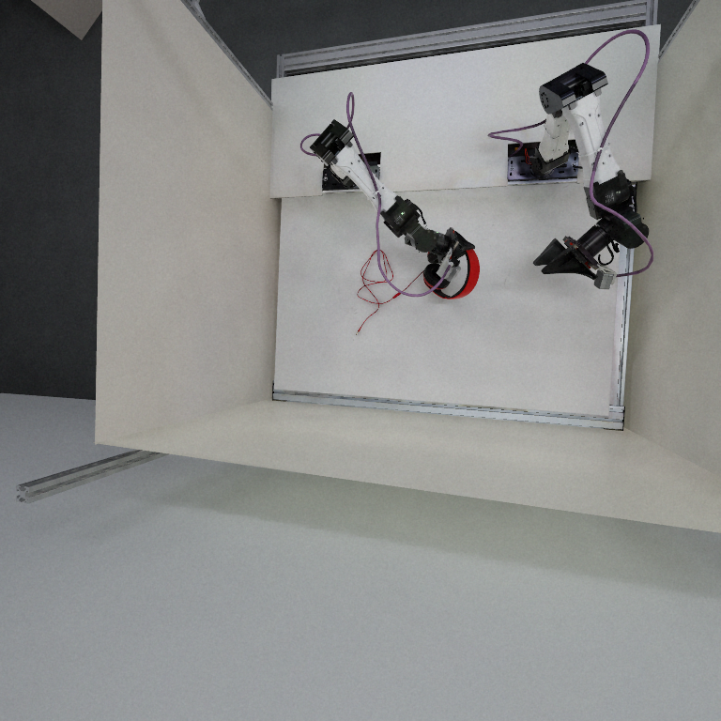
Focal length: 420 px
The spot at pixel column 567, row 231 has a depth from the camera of 1.30 meters.
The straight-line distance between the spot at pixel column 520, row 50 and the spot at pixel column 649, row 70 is 0.37 meters.
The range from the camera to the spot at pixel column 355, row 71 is 1.45 meters.
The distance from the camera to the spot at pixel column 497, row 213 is 1.35 meters.
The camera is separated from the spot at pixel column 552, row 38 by 1.34 meters.
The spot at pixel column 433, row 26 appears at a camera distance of 2.13 meters.
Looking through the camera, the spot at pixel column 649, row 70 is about 1.23 meters away.
